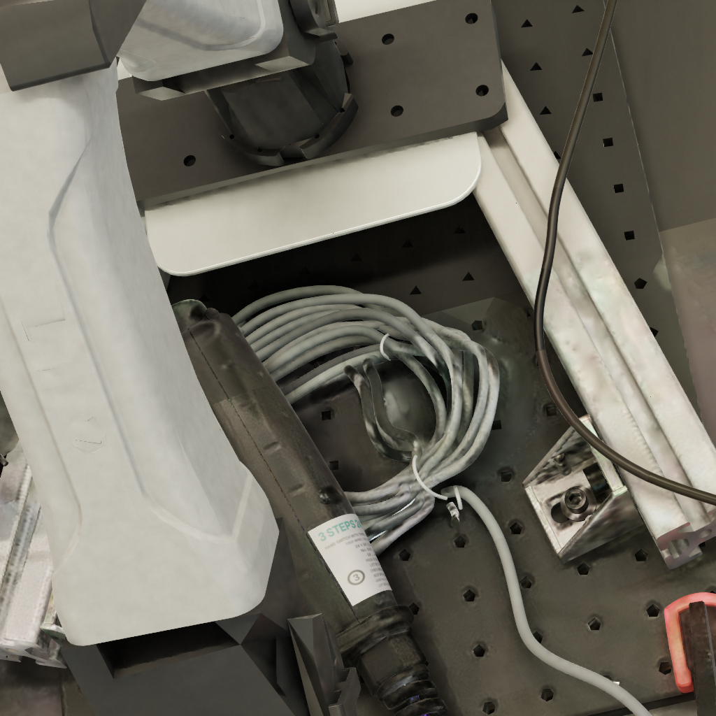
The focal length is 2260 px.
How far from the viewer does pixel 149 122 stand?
106.2cm

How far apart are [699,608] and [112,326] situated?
36.5 centimetres

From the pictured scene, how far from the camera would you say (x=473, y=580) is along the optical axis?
978mm

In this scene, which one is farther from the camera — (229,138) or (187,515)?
(229,138)

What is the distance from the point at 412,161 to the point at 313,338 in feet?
0.301

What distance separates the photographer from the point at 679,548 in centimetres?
94.5

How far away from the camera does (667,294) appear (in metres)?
1.010

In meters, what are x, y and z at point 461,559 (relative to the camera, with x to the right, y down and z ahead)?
(0.045, 0.088, 0.984)

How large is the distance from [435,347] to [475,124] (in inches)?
4.06

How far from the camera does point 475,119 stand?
1.013 metres

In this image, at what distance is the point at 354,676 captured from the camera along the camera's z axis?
74.0 cm

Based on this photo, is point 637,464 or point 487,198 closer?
point 637,464

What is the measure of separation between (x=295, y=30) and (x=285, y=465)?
0.186 metres

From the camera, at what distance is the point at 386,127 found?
1.024m

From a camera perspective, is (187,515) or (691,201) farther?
(691,201)

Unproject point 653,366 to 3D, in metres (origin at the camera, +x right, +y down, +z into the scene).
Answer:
(0.125, 0.004, 0.952)

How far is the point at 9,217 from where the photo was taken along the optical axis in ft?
2.092
